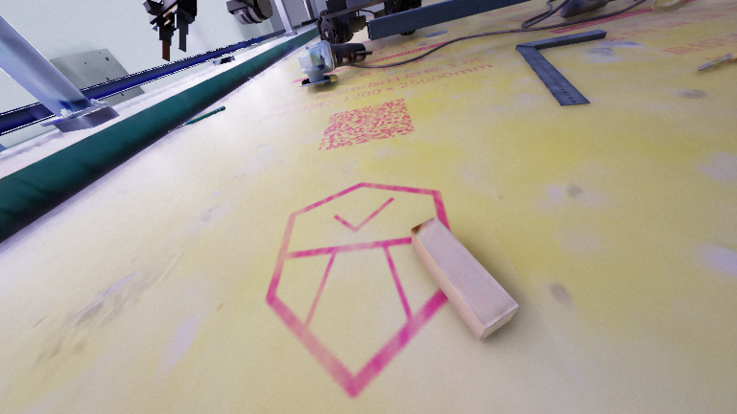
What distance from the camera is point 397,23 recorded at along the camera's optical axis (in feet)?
1.34

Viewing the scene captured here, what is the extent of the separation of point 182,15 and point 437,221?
81.3cm

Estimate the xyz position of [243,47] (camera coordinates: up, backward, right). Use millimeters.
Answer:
(920, -1226, -721)

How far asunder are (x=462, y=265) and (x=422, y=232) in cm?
3.0

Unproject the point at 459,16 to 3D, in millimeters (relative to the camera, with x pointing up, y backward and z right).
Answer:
(374, -419, 178)

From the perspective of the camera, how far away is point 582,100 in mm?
253

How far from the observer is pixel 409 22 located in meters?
0.41

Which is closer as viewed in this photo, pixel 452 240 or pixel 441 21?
pixel 452 240

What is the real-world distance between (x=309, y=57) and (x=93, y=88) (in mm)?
589

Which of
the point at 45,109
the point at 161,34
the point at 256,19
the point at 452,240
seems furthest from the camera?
the point at 256,19

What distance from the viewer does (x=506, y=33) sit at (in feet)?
1.88

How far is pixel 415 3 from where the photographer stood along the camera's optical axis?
0.76 m

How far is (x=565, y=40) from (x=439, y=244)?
1.783 feet

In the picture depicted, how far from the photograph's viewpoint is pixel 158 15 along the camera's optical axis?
55.1 centimetres

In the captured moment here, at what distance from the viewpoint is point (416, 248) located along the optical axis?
0.486 feet

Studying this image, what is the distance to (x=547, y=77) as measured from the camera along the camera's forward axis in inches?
12.44

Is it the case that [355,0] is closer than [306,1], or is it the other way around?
[306,1]
